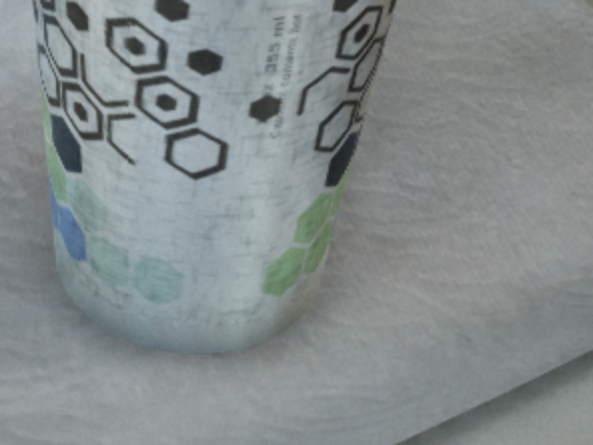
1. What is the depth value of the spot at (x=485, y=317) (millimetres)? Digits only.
848
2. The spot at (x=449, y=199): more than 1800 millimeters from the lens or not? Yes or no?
no
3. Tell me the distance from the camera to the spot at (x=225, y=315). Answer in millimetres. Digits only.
820
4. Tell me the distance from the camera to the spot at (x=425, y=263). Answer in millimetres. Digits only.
861
